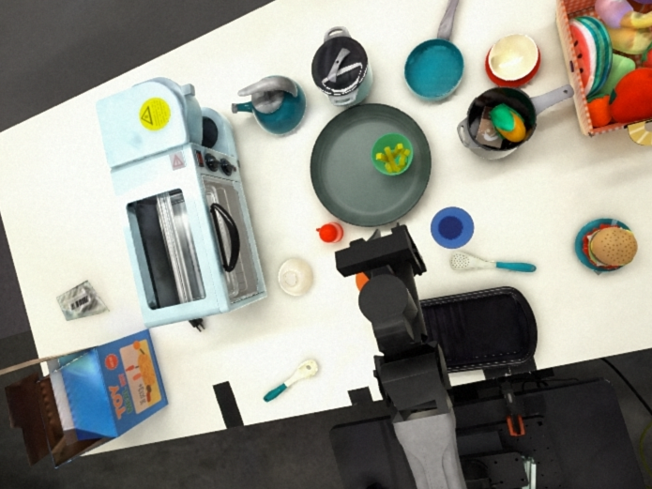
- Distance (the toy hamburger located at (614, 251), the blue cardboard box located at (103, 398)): 103.2 centimetres
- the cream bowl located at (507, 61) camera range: 73.8 centimetres
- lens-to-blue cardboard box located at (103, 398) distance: 84.2 centimetres
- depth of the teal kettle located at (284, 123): 82.7 centimetres
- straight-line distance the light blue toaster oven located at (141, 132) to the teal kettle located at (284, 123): 27.7 centimetres
